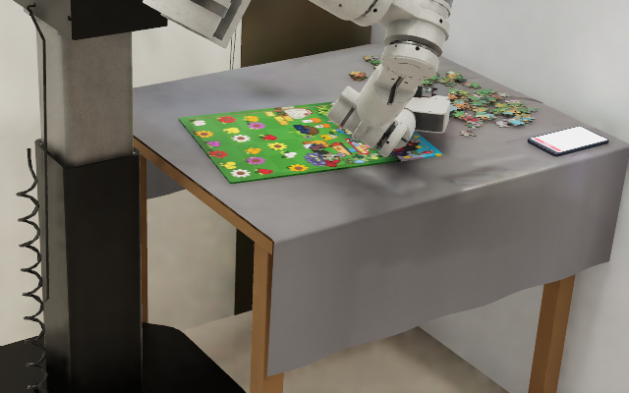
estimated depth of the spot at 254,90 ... 259 cm
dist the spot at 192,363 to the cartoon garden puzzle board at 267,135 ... 49 cm
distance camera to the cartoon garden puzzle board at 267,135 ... 238 cm
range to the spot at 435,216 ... 219 cm
